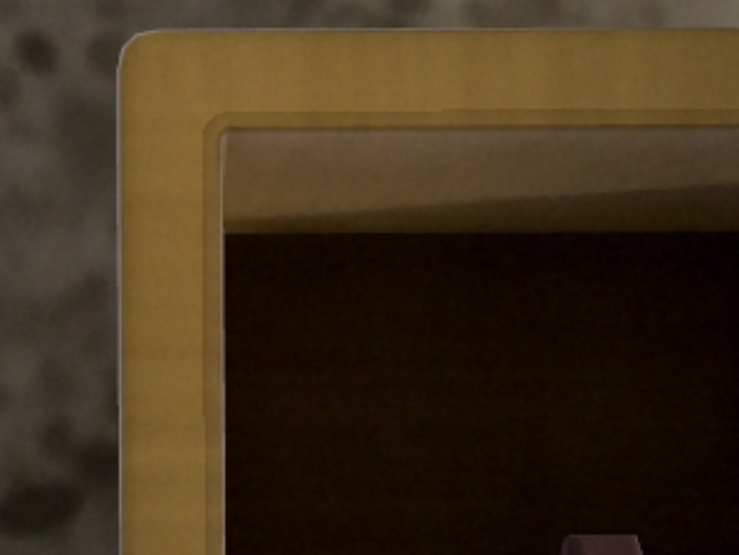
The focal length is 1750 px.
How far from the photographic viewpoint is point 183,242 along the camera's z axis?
10.1 centimetres

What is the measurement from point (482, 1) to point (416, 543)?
74 mm

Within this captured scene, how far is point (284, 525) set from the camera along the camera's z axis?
0.755ft

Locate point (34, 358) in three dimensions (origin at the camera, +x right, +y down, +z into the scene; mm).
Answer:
(-46, 11, 237)

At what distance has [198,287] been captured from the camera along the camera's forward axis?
0.101 m

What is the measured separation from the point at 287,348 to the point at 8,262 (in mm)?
40

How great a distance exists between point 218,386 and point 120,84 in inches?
0.73

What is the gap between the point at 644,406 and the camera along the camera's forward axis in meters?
0.235

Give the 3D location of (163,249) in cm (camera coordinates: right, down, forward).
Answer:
(-1.2, -0.2, 10.1)

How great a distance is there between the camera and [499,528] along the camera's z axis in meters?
0.233

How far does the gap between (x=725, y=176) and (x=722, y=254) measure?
0.098 metres

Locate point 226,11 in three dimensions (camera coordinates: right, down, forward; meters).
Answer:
(-0.020, -0.036, 0.240)

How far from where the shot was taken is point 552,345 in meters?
0.234

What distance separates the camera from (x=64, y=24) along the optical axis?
23.8 cm

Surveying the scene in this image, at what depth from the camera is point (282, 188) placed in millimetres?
148

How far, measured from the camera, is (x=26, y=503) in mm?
236
